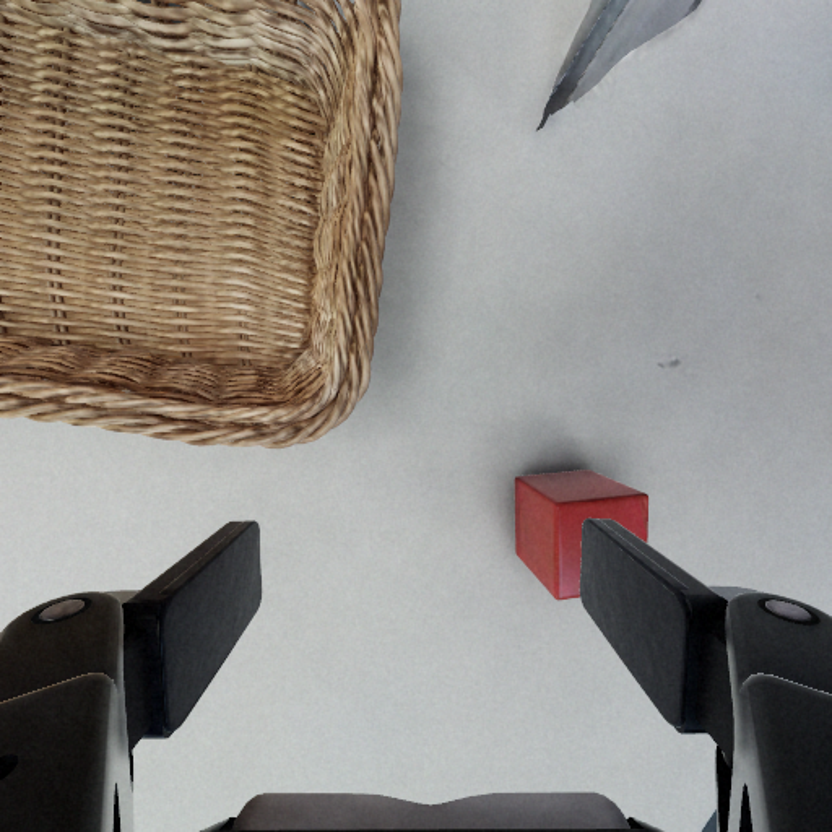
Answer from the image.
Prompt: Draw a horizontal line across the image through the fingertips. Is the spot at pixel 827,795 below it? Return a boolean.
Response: True

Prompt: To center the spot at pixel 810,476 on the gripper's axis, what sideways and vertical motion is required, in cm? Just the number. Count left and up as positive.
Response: (-26.7, -2.2)

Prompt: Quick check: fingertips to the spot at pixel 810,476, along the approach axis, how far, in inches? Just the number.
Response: 6.3

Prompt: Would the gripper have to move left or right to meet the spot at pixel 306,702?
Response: left

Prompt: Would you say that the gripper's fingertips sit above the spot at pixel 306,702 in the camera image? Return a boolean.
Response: True

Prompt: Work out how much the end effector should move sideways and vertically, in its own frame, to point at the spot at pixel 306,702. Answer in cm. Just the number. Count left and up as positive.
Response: (6.5, -14.5)

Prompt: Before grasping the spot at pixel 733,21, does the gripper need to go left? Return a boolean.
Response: False

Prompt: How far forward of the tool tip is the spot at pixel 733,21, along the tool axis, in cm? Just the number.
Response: 11.9

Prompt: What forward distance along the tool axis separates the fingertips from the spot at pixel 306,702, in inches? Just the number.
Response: 4.4

